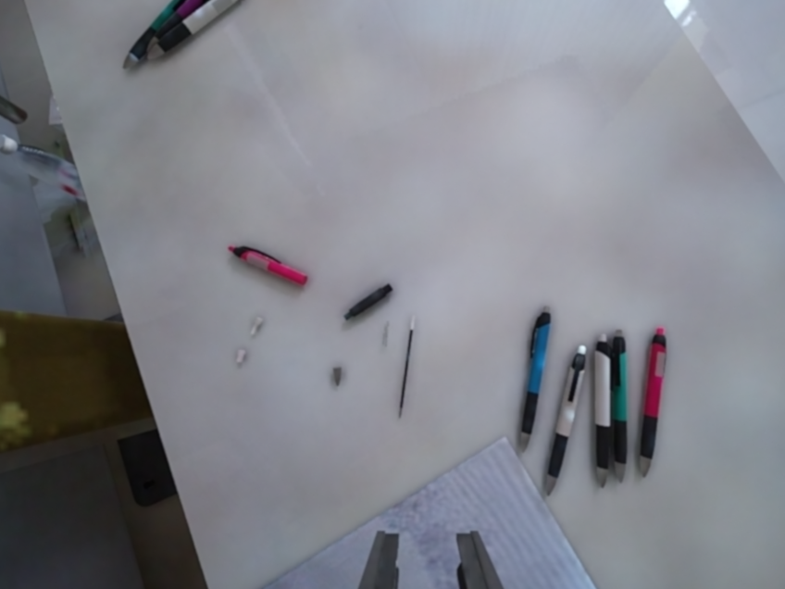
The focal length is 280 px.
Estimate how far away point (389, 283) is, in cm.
27.4
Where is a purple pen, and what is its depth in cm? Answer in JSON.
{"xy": [176, 19], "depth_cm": 31.2}
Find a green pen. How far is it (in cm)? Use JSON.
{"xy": [619, 455], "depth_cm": 25.3}
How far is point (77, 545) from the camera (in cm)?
44.3
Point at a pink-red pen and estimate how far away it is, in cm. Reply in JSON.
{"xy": [645, 450], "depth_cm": 25.4}
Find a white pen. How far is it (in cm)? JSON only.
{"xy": [555, 450], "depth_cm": 25.4}
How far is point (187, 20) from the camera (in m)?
0.31
